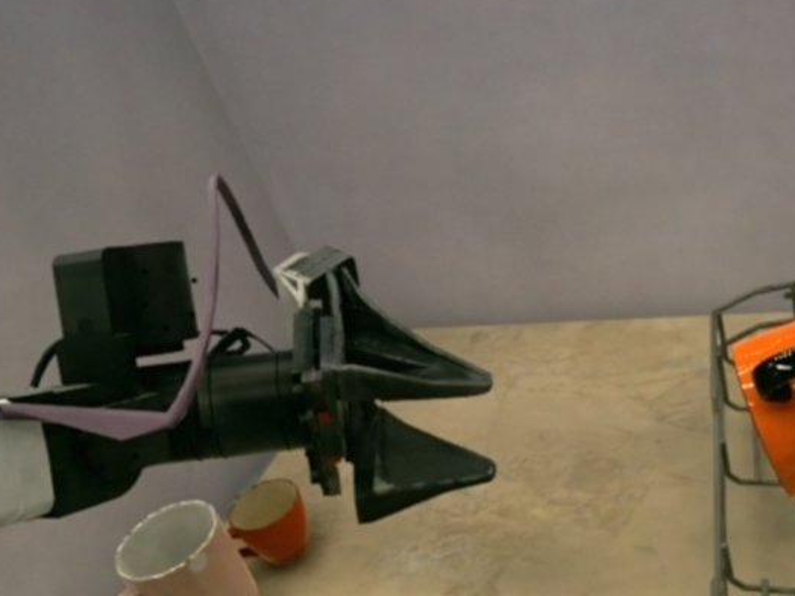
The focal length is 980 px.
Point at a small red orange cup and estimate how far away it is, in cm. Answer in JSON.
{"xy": [275, 526], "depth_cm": 81.5}
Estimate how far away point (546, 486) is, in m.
0.823
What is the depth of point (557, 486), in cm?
81.9
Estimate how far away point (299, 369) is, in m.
0.510
